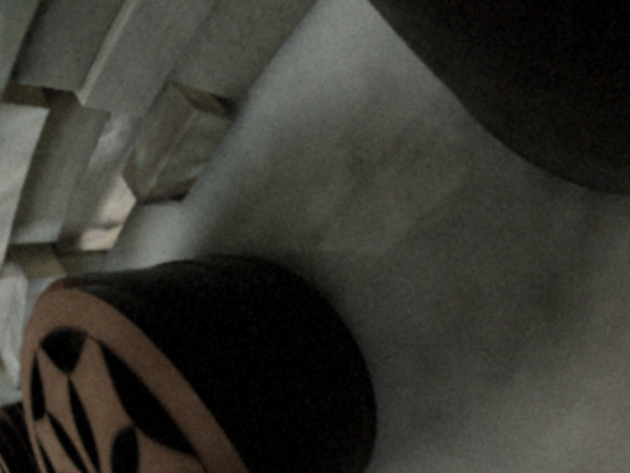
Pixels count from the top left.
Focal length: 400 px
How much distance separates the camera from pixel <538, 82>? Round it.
4 centimetres
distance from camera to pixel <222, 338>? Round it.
10 centimetres
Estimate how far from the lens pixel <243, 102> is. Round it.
17 centimetres
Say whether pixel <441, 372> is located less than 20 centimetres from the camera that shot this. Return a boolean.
true
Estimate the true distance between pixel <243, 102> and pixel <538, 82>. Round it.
15 centimetres
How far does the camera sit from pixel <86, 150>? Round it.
15 centimetres
